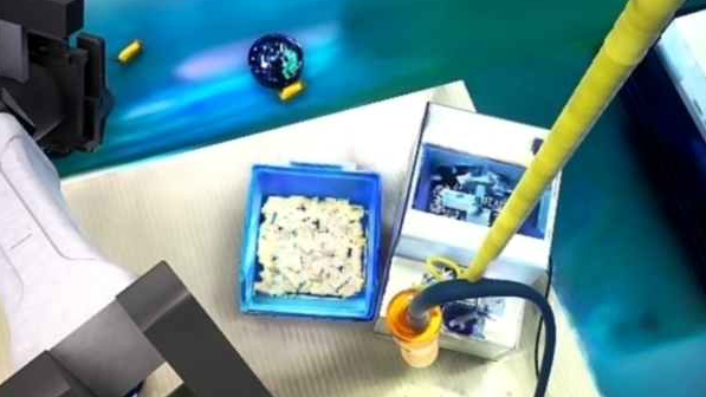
| the blue bin seen at (280, 176) distance from viewpoint | 702 millimetres |
| camera range to pixel (217, 175) | 750 millimetres |
| the dark cable seen at (455, 290) depth value | 387 millimetres |
